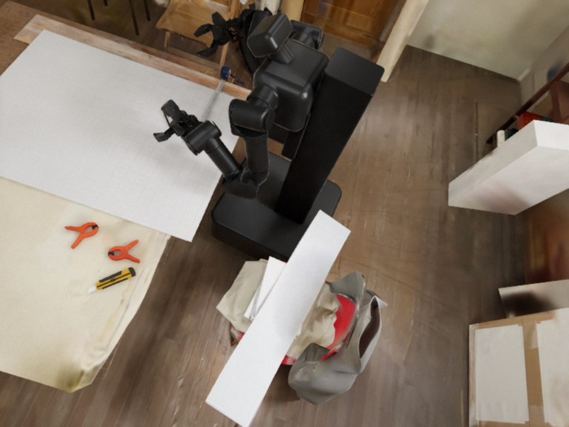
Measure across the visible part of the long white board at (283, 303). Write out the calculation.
Actual span ≈ 99.4 cm
Endpoints: (226, 415), (329, 215)
Span in the image = √((329 − 226)² + (415 − 215)²) = 225 px
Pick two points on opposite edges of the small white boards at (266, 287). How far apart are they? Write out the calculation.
Actual span ≈ 27.2 cm
Endpoints: (255, 317), (277, 260)
Span in the image = √((277 − 255)² + (317 − 260)²) = 61 px
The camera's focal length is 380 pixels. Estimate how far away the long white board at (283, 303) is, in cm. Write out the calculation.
Depth = focal length × actual span ÷ span in the image = 380 × 99.4 ÷ 225 = 167.9 cm
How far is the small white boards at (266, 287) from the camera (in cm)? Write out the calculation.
Depth = focal length × actual span ÷ span in the image = 380 × 27.2 ÷ 61 = 169.4 cm
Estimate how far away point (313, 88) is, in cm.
131.4
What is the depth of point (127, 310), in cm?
138.7
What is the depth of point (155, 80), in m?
1.863
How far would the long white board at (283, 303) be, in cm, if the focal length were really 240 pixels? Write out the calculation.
Depth = focal length × actual span ÷ span in the image = 240 × 99.4 ÷ 225 = 106.0 cm
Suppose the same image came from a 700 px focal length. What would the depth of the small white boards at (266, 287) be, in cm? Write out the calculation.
Depth = focal length × actual span ÷ span in the image = 700 × 27.2 ÷ 61 = 312.1 cm
